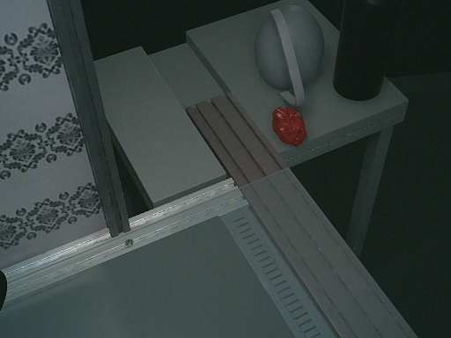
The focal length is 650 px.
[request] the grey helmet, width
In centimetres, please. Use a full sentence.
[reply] For the grey helmet, the width is 12.4 cm.
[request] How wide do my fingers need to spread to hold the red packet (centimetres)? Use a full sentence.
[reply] For the red packet, the width is 5.7 cm.
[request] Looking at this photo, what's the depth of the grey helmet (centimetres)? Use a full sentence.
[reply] The grey helmet lies at roughly 107.9 cm from the camera.
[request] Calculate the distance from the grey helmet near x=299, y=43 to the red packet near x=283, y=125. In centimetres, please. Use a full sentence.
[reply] The grey helmet near x=299, y=43 and the red packet near x=283, y=125 are 14.2 cm apart.
